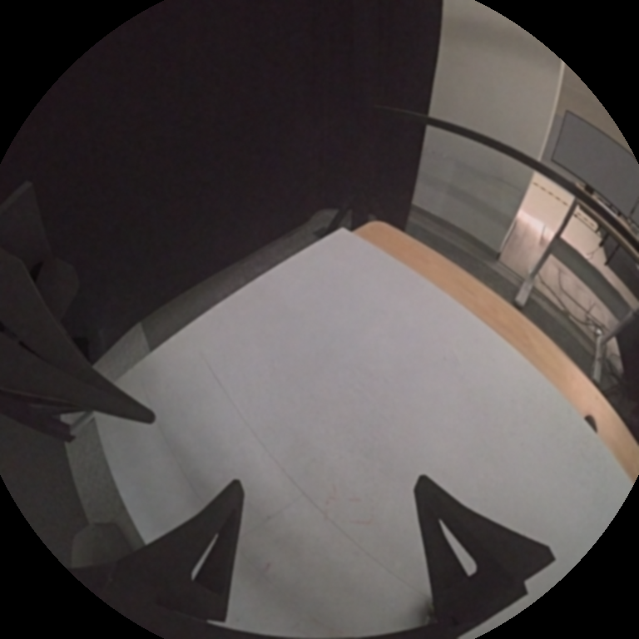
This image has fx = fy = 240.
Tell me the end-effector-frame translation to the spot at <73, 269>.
13.1 centimetres left; 11.1 centimetres up; 1.0 centimetres forward
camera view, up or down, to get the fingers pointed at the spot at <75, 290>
Up
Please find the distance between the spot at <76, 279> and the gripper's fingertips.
Roughly 17.3 centimetres
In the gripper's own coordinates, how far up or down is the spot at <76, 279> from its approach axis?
10.6 centimetres up
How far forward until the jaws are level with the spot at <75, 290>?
Roughly 1.5 centimetres
